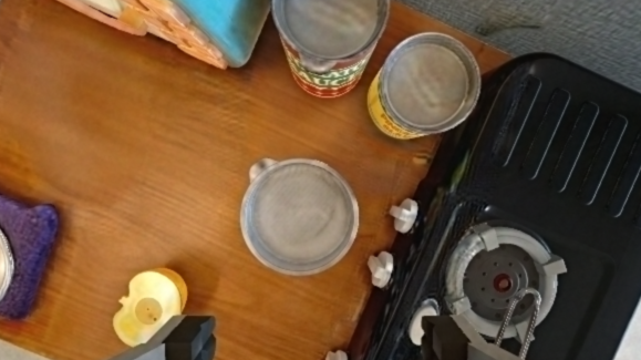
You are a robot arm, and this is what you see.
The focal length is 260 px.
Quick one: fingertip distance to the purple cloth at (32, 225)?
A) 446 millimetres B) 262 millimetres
B

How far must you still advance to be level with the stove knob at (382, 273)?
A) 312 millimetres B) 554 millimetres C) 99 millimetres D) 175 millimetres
C

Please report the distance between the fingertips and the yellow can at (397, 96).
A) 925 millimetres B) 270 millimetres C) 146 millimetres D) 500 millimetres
C

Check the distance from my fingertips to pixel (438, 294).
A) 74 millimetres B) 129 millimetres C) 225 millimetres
B

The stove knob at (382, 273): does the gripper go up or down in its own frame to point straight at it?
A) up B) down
B

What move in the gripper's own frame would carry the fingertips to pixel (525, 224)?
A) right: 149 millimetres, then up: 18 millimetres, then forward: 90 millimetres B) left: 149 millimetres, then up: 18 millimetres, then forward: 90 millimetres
A

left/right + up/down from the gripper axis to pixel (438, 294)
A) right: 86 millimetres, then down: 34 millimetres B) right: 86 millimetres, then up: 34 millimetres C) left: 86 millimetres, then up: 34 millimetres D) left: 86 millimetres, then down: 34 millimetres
A

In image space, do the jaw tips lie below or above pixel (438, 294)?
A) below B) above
A

